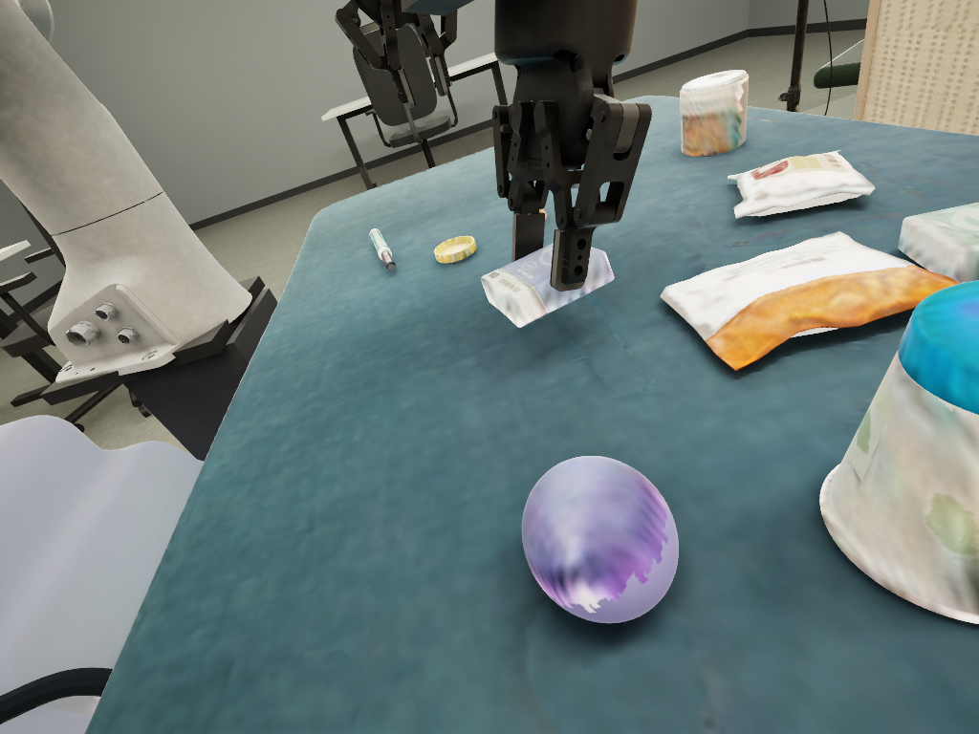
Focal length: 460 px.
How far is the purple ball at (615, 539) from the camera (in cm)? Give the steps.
True span: about 5.4 cm
Edge pixels: (522, 539), (677, 539)
Span in pixels = 677 - 522 = 155 px
Distance from the camera = focal length * true span / span in pixels = 460 * 5.4 / 155 = 16.0 cm
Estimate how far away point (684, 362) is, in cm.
28.1
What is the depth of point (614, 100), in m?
0.225
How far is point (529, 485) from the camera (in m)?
0.240
